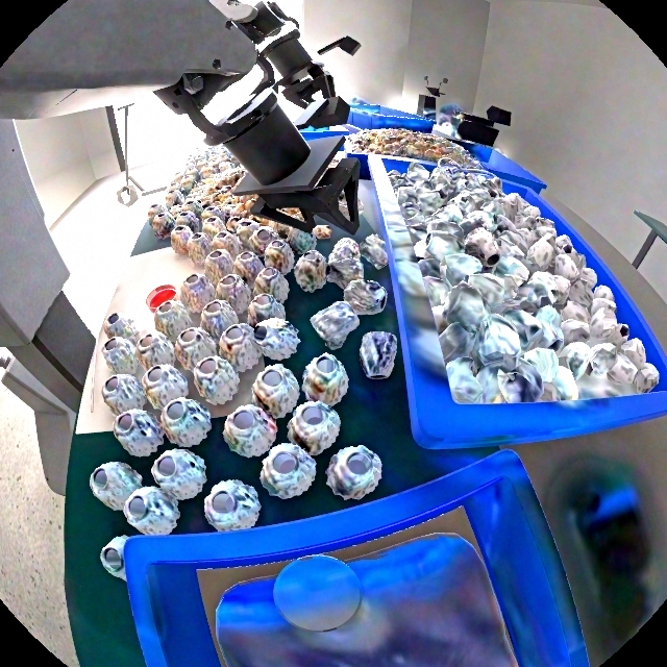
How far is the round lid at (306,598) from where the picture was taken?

Roughly 12.3 centimeters

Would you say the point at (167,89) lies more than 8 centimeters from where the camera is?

Yes

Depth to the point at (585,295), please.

Roughly 29.1 centimeters

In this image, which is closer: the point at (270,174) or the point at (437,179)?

The point at (270,174)

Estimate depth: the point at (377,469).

Roughly 19.2 centimeters

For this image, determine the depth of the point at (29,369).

Roughly 33.4 centimeters

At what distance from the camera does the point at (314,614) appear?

Roughly 11.7 centimeters

